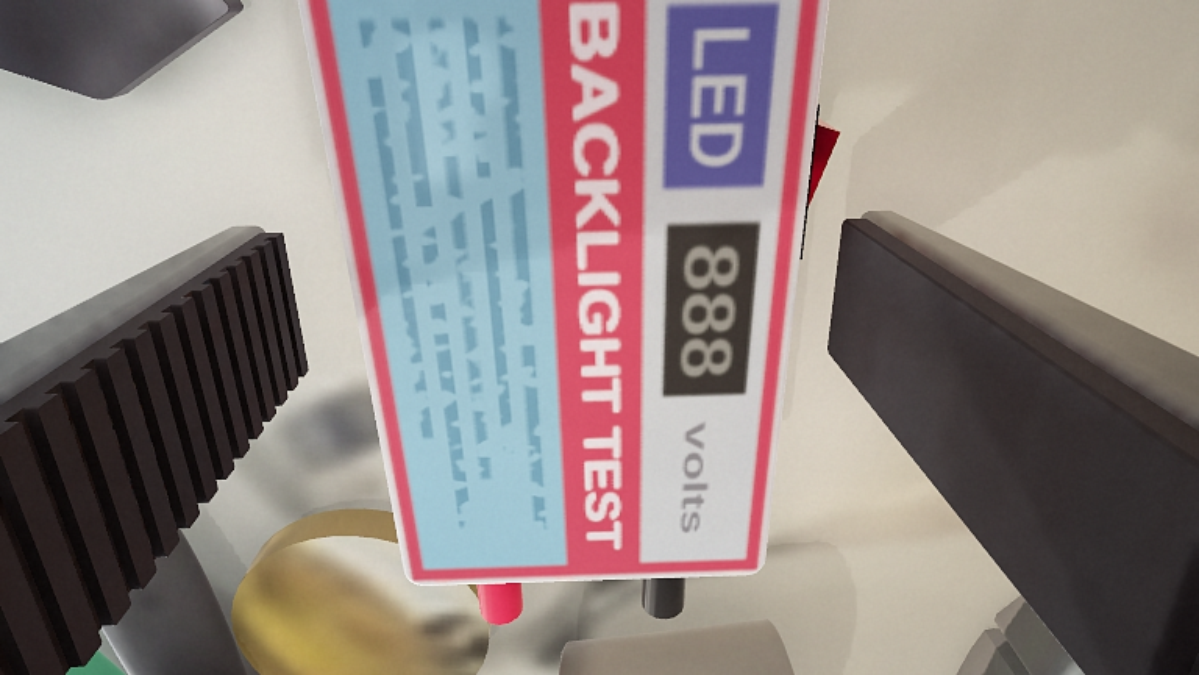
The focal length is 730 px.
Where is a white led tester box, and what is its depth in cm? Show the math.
Position in the image: (559, 228)
Edge pixels: (355, 312), (792, 312)
Size in the image = 792 − 355 = 437 px
Real size ≈ 5.6 cm
Distance = focal length × real size ÷ size in the image = 730 × 5.6 ÷ 437 = 9.4 cm
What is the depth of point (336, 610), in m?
0.147
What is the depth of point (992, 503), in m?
0.065
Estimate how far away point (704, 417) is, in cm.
10.1
